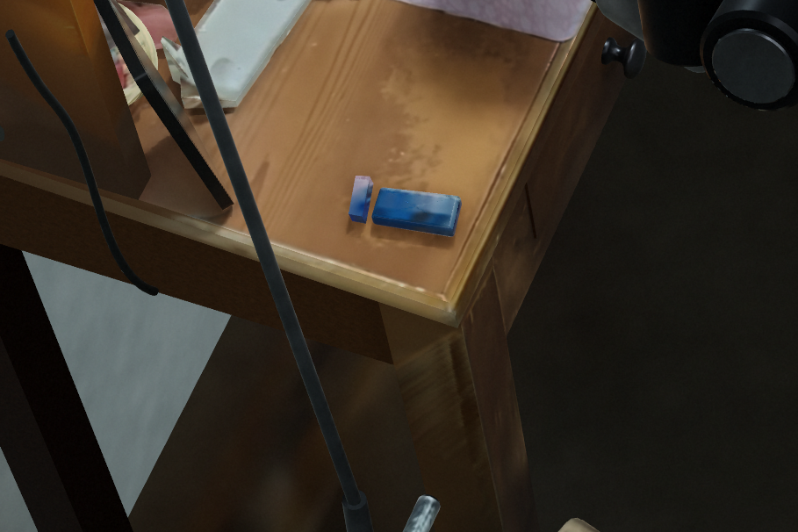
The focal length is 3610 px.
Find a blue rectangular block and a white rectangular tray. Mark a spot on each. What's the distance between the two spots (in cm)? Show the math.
Blue rectangular block: pixel (441, 213), depth ≈ 216.6 cm
White rectangular tray: pixel (233, 21), depth ≈ 226.4 cm
Gap in the image plane ≈ 17.6 cm
Depth gap = 226.4 - 216.6 = 9.8 cm
Distance = √(gap in the image plane² + depth gap²) = √(17.6² + 9.8²) = 20.1 cm
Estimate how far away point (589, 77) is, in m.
2.288
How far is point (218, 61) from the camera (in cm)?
224.9
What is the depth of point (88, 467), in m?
2.694
